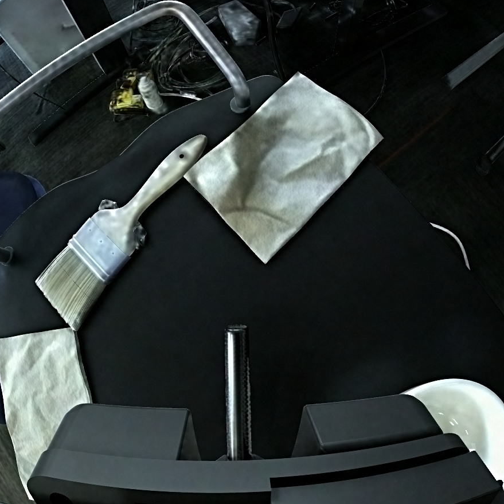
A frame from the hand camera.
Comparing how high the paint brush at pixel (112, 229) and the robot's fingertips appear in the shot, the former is higher.
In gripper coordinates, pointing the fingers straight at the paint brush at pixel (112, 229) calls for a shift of 10.5 cm left and 6.7 cm up.
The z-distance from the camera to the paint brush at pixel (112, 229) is 29.4 cm.
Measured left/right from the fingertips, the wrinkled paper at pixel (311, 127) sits 7.3 cm right.
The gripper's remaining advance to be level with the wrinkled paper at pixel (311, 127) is 21.1 cm.
